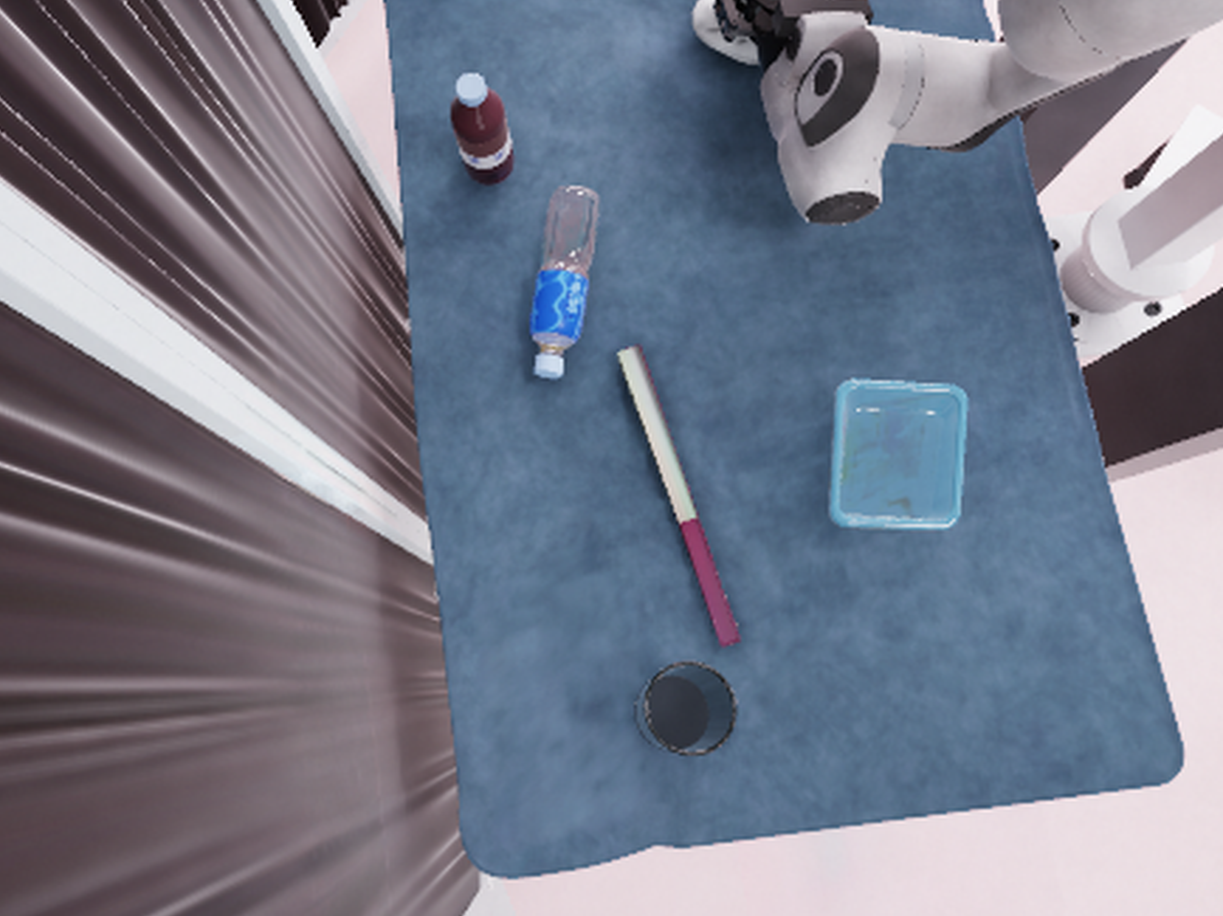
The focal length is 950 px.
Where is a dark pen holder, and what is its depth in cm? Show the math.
Pixel: (680, 717)
Edges: (654, 745), (722, 676)
Apparent size = √((722 - 654)² + (745 - 676)²) = 97 px
Physical size ≈ 9.0 cm
Depth = focal length × physical size / apparent size = 950 × 9.0 / 97 = 88.1 cm
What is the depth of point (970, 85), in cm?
84.9
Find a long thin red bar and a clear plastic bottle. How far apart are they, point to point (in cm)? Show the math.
Long thin red bar: pixel (652, 421), depth ≈ 101.2 cm
Clear plastic bottle: pixel (559, 325), depth ≈ 100.9 cm
Offset in the image plane ≈ 14.1 cm
Depth offset = 101.2 - 100.9 = 0.3 cm
Straight-line distance = √(offset in the image plane² + depth offset²) = √(14.1² + 0.3²) = 14.1 cm
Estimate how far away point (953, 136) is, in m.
0.880
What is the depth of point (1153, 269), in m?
1.374
